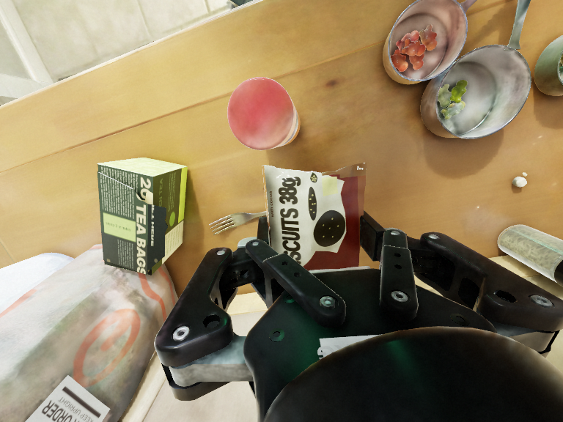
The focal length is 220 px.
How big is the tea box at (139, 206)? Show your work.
Real size ~ 15.4 cm
Edge pixels: (135, 271), (143, 157)
Size in the image = sqrt((143 - 135)**2 + (271 - 157)**2) = 114 px
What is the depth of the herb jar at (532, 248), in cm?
26.3
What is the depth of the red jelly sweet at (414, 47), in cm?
22.0
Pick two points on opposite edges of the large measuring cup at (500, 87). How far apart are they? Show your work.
Real size ~ 7.8 cm
Edge pixels: (468, 52), (520, 109)
Size in the image = sqrt((520 - 468)**2 + (109 - 52)**2) = 77 px
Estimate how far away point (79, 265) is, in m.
0.32
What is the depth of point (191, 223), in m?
0.35
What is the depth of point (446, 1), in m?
0.21
